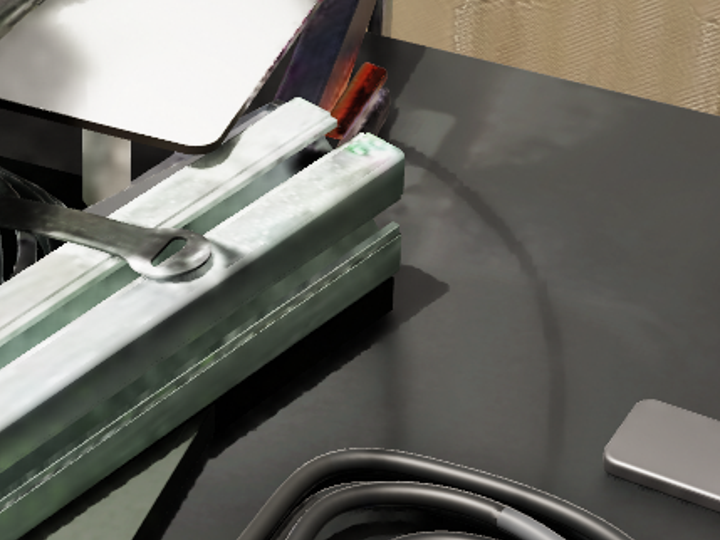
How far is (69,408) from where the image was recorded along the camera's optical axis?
87.9cm

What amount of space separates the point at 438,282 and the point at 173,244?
0.092 m

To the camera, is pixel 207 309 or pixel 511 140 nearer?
pixel 207 309

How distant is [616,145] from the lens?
104.8cm

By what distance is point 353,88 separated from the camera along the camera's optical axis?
1035 millimetres

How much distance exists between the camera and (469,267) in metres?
0.999

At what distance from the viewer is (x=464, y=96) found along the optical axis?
106.4 cm

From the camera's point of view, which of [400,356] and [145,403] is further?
[400,356]

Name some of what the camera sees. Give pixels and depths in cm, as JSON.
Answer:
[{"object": "cable coil", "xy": [516, 512], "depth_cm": 89.7}]

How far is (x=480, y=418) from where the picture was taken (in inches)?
37.33

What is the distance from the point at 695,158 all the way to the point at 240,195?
0.159 meters

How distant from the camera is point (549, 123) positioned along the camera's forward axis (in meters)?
1.055

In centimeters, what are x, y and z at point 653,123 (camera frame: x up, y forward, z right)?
(4.2, 105.7, 8.4)

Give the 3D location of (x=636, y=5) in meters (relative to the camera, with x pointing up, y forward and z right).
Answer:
(0.106, 1.472, 0.111)

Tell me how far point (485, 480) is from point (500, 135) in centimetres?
16.6

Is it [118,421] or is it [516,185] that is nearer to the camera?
[118,421]

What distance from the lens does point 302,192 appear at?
0.936 m

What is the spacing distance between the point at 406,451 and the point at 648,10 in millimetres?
565
